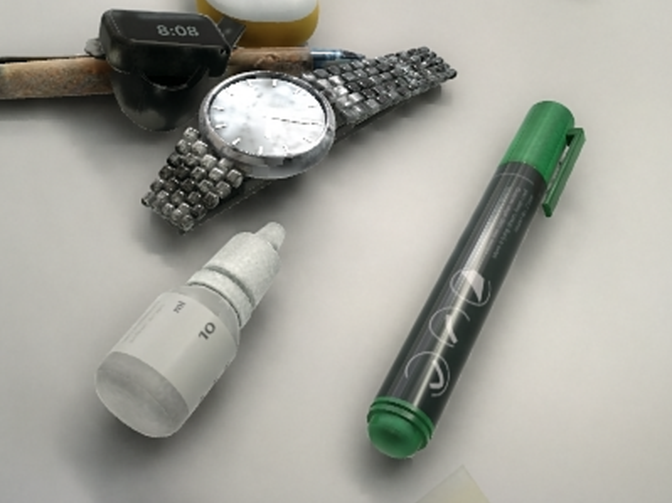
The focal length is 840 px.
The white dropper bottle at [170, 352] and the marker at [464, 280]: how much farther off is the second one?
=> 3.2 cm
How far away from the viewer does the silver wristwatch at [255, 118] sit?
=> 24.0 cm
How far back from the lens is the surface at [51, 187]?
=> 23.7 cm
